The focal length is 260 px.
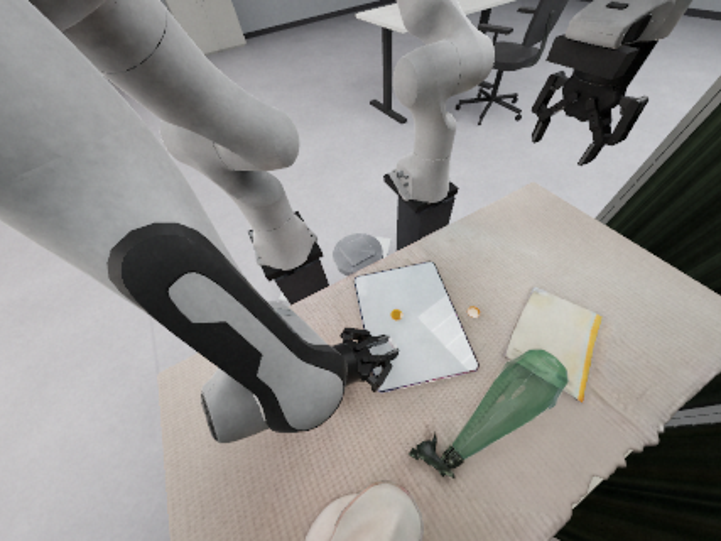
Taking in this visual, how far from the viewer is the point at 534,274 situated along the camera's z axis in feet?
2.171

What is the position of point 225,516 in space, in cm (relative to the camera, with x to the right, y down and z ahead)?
(-23.1, 42.6, 45.5)

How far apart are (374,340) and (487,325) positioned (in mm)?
280

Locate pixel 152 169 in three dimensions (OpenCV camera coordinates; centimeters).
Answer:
(-14.4, -7.0, 18.6)

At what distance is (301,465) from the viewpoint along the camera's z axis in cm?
48.4

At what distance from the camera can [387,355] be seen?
20.18 inches

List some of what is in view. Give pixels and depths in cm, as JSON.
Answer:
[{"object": "white board", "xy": [444, 337], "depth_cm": 58.8}]

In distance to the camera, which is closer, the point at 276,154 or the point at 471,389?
the point at 276,154

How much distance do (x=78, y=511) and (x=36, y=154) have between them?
1.670 m

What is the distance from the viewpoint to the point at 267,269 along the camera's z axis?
28.68 inches

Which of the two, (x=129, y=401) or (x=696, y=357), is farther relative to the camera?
(x=129, y=401)

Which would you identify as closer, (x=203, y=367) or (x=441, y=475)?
(x=441, y=475)

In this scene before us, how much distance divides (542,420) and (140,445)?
1.572 m

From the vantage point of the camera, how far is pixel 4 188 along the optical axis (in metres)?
0.150

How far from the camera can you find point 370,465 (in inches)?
18.58

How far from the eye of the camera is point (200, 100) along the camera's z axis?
361 mm

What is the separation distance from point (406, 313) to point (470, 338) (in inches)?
6.14

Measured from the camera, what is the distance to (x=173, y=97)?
13.40 inches
